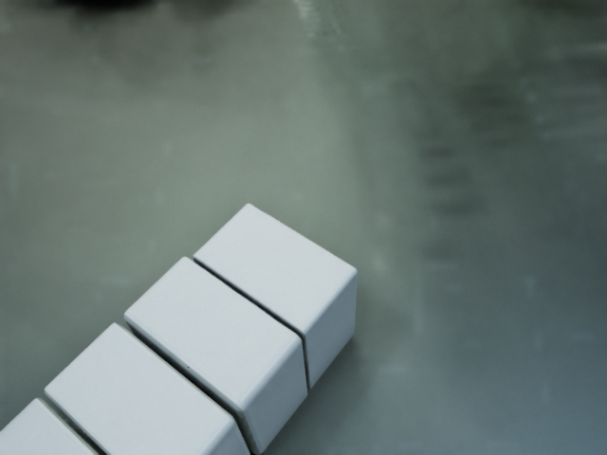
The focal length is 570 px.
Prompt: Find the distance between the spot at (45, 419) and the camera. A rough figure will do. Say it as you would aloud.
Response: Twelve centimetres.

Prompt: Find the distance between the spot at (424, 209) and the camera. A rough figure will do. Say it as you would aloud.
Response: Nineteen centimetres.

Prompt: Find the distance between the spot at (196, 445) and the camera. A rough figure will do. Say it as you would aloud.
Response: Eleven centimetres.

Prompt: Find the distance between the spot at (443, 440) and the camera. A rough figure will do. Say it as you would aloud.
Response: Fifteen centimetres.

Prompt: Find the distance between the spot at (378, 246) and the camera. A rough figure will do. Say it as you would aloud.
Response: Nineteen centimetres.

